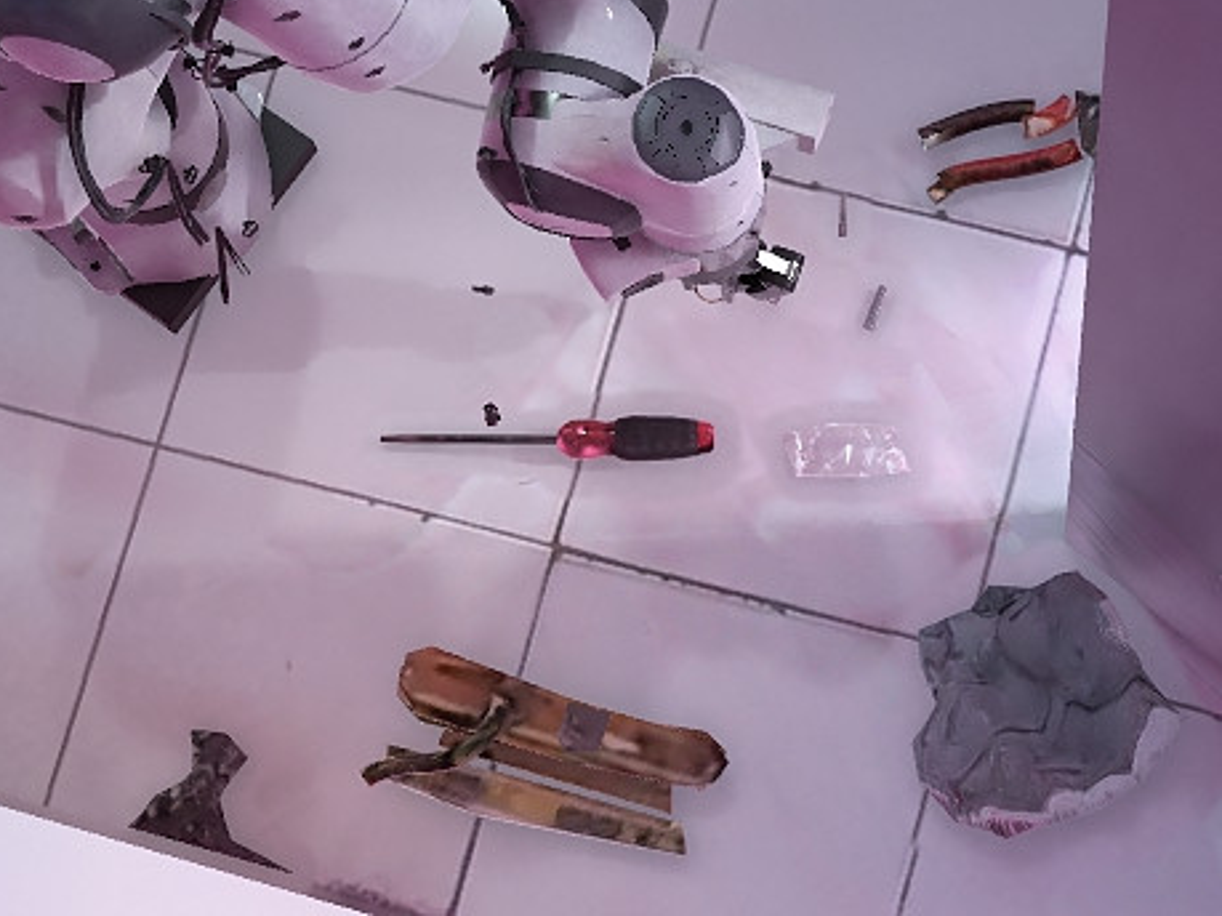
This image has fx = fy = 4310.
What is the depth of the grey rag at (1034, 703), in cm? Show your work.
Real size ≈ 17.1 cm
Edge pixels: (918, 776), (1130, 643)
Apparent size = √((1130 - 918)² + (776 - 643)²) = 250 px
Distance from the camera = focal length × real size / apparent size = 4310 × 17.1 / 250 = 294.8 cm
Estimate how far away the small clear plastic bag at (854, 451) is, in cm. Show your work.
Real size ≈ 8.0 cm
Edge pixels: (788, 451), (901, 451)
Apparent size = 901 - 788 = 113 px
Distance from the camera = focal length × real size / apparent size = 4310 × 8.0 / 113 = 305.1 cm
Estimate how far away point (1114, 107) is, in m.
2.01
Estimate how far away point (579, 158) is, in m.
2.68
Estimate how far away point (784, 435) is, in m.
3.04
